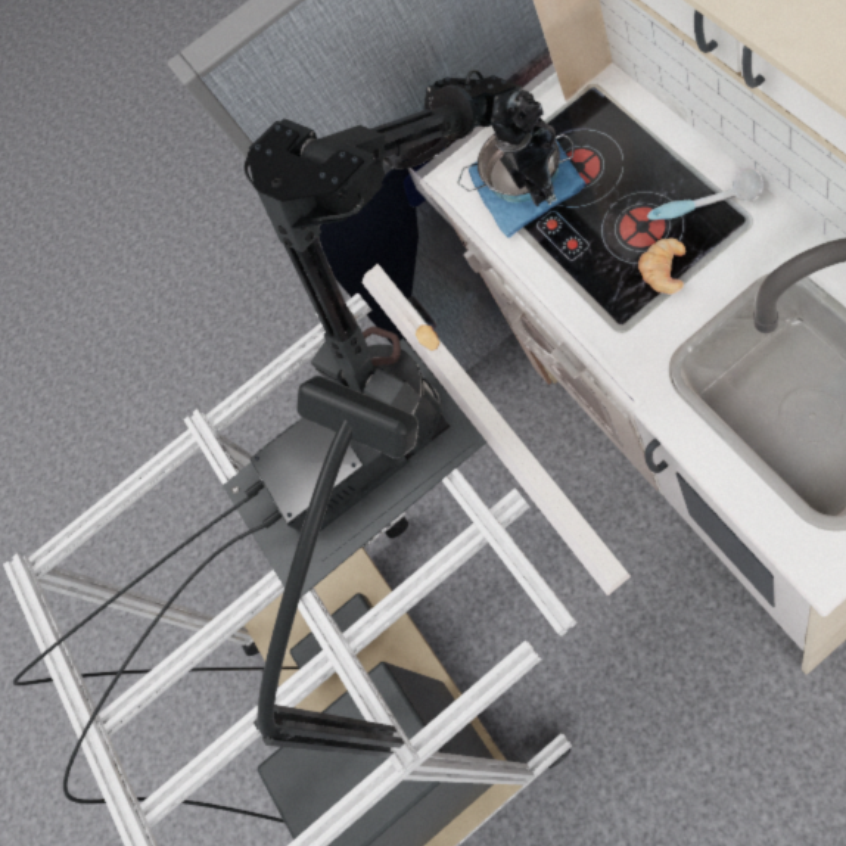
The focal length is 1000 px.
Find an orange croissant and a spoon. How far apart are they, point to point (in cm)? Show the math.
Orange croissant: at (649, 266), depth ≈ 105.6 cm
Spoon: at (743, 187), depth ≈ 110.0 cm
Offset across the image ≈ 14.1 cm
Depth offset = 110.0 − 105.6 = 4.4 cm
Distance = √(offset across the image² + depth offset²) = √(14.1² + 4.4²) = 14.8 cm
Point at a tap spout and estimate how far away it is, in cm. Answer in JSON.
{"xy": [840, 254], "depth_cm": 83.7}
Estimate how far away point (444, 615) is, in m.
1.619
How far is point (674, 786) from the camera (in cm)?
142.5
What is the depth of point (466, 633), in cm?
159.7
